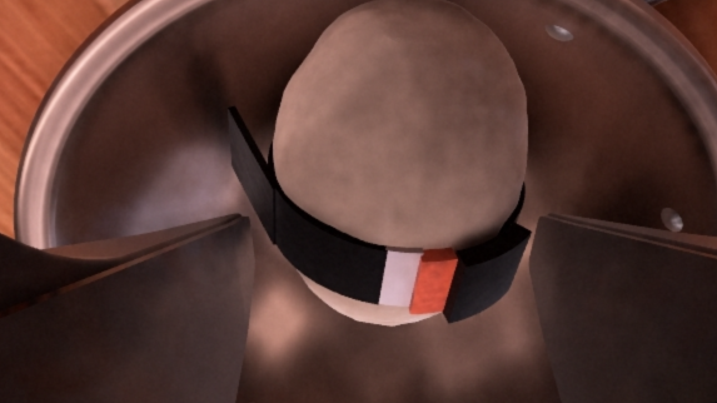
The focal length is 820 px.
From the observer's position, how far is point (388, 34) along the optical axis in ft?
0.312

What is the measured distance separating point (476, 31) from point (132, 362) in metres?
0.056

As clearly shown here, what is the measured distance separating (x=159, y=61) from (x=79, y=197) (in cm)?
2.4

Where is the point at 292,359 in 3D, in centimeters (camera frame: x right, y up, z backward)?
(-1.2, -2.9, -14.8)

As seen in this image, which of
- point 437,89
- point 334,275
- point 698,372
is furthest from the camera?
point 334,275

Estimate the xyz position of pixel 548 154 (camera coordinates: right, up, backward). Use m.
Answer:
(0.030, 0.007, -0.130)

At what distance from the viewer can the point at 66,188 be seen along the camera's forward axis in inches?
4.38

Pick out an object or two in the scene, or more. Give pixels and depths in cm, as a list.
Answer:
- rice ball [444,187]: 10.2 cm

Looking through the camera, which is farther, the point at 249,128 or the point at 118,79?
the point at 249,128

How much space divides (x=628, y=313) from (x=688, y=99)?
0.028m

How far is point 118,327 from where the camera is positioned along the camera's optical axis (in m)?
0.062

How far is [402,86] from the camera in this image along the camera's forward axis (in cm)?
9.5

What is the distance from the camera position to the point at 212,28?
103mm

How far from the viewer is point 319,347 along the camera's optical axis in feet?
0.490

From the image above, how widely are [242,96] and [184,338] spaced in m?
0.051

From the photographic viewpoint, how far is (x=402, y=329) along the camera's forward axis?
15.0 centimetres

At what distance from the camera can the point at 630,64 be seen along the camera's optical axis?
0.100 meters

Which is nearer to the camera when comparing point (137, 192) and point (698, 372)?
point (698, 372)
